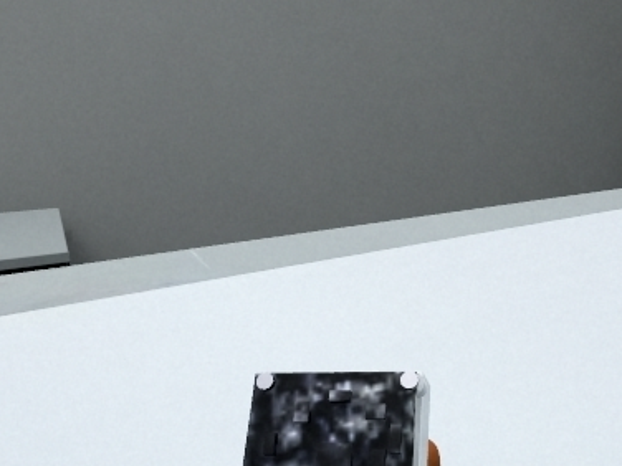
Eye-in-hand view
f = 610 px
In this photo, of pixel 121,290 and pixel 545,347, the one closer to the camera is pixel 545,347.
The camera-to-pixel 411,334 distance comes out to 449 mm.
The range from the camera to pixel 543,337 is 420 mm.
